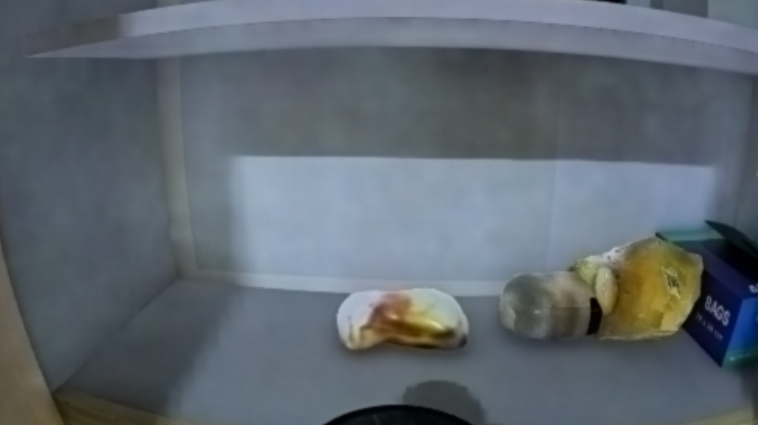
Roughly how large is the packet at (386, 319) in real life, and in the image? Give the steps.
Real size ~ 12.8 cm
Opposite edges: (337, 319), (465, 319)
Size in the image = 465 - 337 = 128 px
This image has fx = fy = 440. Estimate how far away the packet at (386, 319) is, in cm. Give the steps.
Depth = focal length * real size / size in the image = 440 * 12.8 / 128 = 44.0 cm
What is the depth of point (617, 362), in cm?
37.6
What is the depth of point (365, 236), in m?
0.52
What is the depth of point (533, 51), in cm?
46.8
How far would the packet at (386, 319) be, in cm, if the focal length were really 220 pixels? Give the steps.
Depth = focal length * real size / size in the image = 220 * 12.8 / 128 = 22.0 cm
